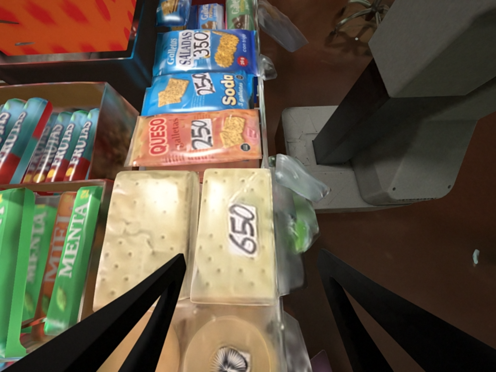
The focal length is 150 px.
Q: Give me the width of the green candy stick located at [69, 313], please. In cm, please. A rough figure will do.
A: 2
Q: How long is it, the pale cracker pack located at [251, 268], in cm? A rough figure will do.
A: 9
Q: Where along the depth axis is the blue cracker pack located at [172, 59], counting from the camera, in cm? A rough figure will do.
A: 17
Q: gripper aperture needed for the pale cracker pack located at [251, 268], in cm? A rough figure will do.
A: 5
Q: The green candy stick located at [69, 313] — depth, in cm? A rough figure will do.
A: 9
Q: Which of the office chair and the salmon orange cracker pack located at [241, 125] is the camera farther from?
A: office chair
